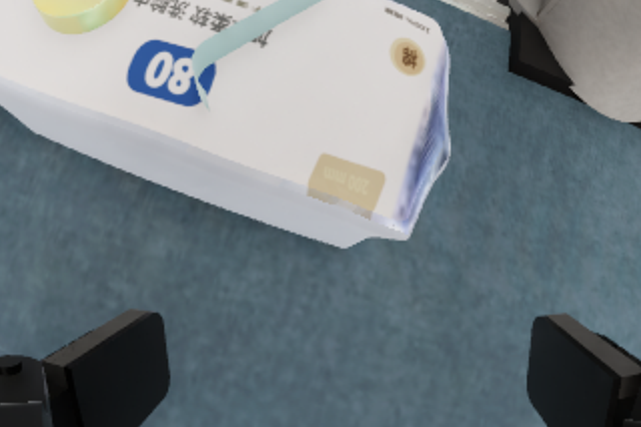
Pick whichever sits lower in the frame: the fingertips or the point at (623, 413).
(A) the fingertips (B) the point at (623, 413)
B

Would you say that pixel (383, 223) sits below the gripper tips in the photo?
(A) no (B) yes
A

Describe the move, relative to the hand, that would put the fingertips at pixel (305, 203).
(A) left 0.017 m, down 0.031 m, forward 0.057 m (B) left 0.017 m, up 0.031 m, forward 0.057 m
B

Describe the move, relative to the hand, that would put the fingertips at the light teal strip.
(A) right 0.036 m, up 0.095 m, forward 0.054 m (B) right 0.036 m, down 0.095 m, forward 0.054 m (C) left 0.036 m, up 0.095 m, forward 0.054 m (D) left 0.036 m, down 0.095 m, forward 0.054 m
C

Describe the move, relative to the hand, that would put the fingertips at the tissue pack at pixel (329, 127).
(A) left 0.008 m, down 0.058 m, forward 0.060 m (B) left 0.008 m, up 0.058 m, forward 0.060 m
B

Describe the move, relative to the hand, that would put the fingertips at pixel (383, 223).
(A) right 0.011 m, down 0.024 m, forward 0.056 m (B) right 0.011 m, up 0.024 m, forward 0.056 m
B

